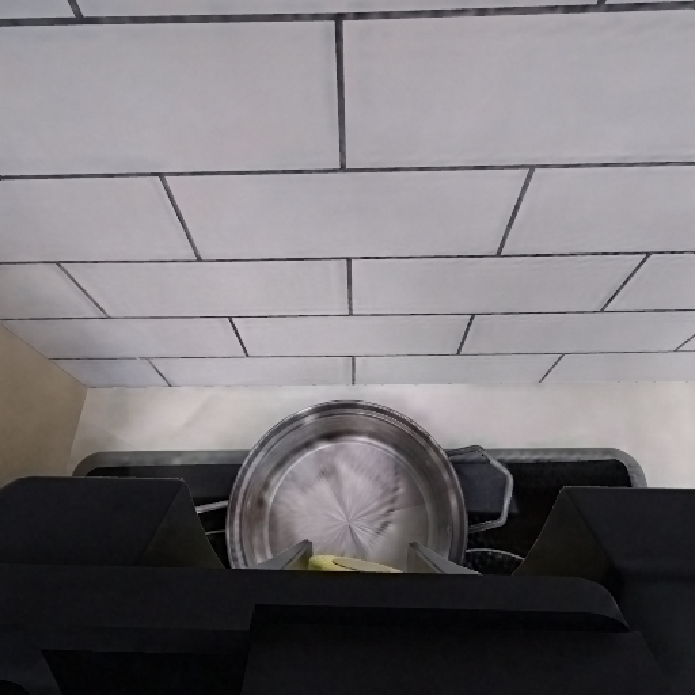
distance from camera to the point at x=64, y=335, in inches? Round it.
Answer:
8 in
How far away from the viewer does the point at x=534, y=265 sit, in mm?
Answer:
160 mm
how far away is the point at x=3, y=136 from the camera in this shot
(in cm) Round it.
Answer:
11 cm
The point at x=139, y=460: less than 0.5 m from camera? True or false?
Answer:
True
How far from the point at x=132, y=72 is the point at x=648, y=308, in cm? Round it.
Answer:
19 cm
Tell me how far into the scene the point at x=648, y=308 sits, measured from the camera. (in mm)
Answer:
185 mm
